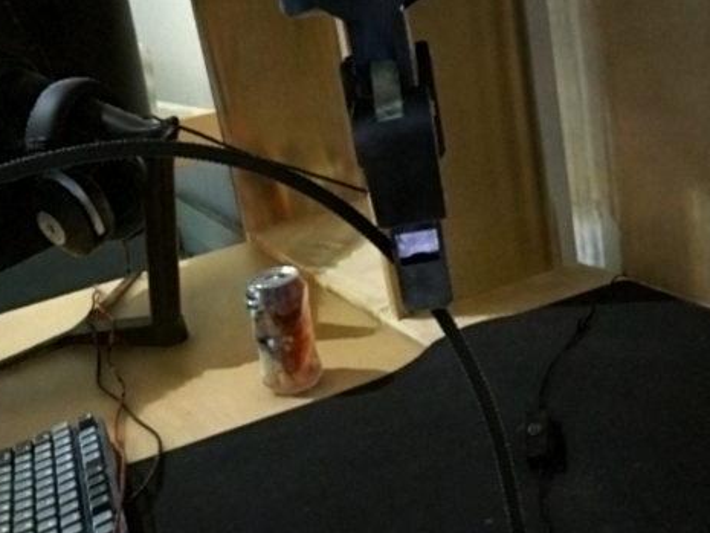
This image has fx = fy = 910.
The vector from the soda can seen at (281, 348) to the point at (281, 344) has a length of 5mm.
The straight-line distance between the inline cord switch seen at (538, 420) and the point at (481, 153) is 384mm.
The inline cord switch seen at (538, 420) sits 725mm from the camera.
